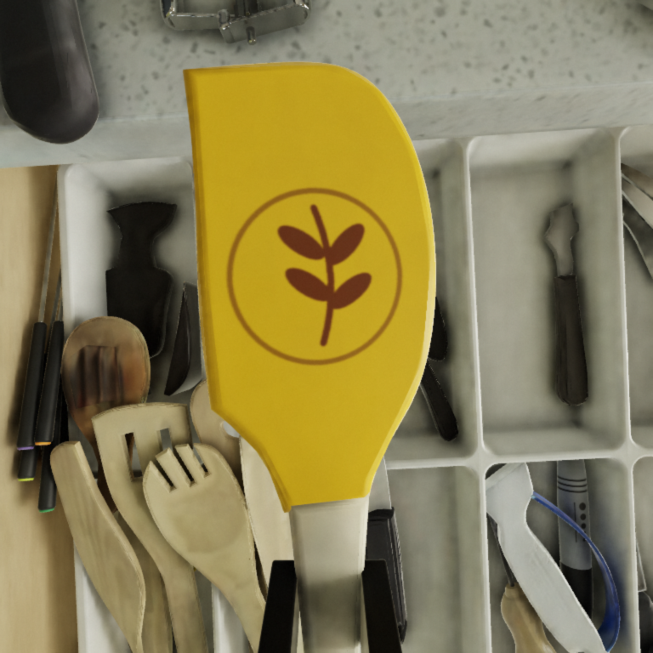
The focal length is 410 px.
distance from camera to the wooden turner at (x=110, y=558)? In cm, please. No need to be exact.
28 centimetres
Looking at this photo, what's the depth of the spatula at (x=354, y=286)? In cm, please. No need to be exact.
10 centimetres
i need the depth for the wooden spoons at (x=206, y=508)
In cm, please. No need to be exact.
27 centimetres
